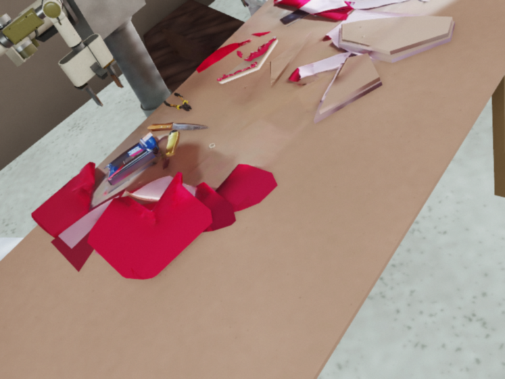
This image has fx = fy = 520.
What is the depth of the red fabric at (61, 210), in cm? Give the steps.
Actual size ≈ 24.7 cm
Endpoints: (42, 228), (94, 181)
Size in the image = √((94 − 42)² + (228 − 181)²) = 70 px
Distance from the camera = focal length × actual size / size in the image = 520 × 24.7 / 70 = 183.5 cm
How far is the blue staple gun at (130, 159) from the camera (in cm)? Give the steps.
Actual size ≈ 21.0 cm
Endpoints: (109, 173), (157, 142)
Size in the image = √((157 − 109)² + (173 − 142)²) = 57 px
Distance from the camera = focal length × actual size / size in the image = 520 × 21.0 / 57 = 191.6 cm
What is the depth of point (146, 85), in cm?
222.1
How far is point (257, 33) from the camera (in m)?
2.328
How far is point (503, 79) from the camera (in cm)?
204.3
